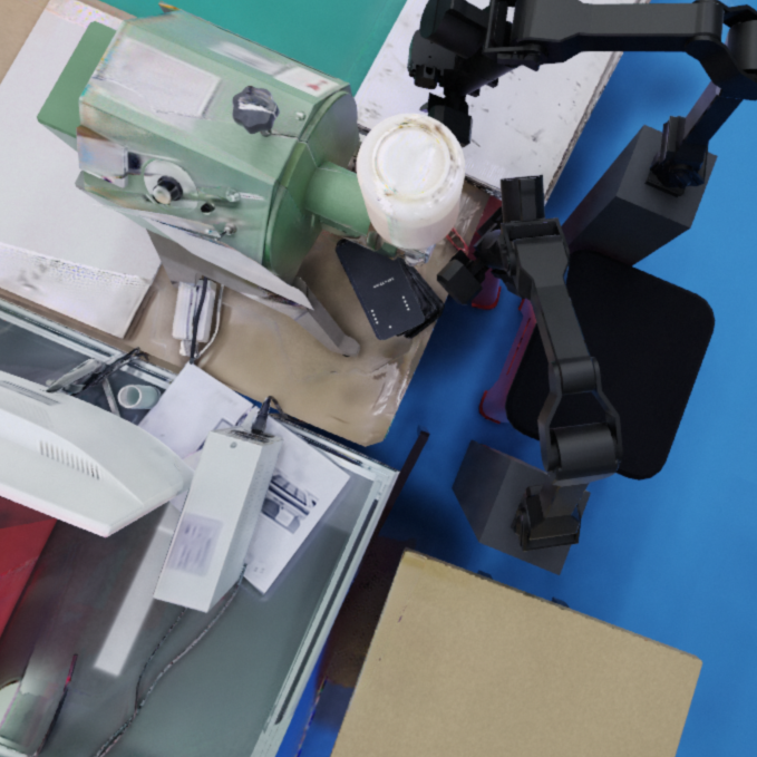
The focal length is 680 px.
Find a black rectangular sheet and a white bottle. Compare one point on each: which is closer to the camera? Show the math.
Black rectangular sheet: pixel (379, 300), depth ≈ 97.3 cm
White bottle: pixel (427, 171), depth ≈ 61.8 cm
Comparison: 61.8 < 97.3
Closer to the camera: white bottle
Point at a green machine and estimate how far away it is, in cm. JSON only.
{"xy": [149, 115], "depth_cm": 71.9}
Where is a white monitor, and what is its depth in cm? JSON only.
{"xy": [27, 429], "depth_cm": 76.5}
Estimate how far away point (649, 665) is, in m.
1.109
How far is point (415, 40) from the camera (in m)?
0.861
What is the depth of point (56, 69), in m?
1.102
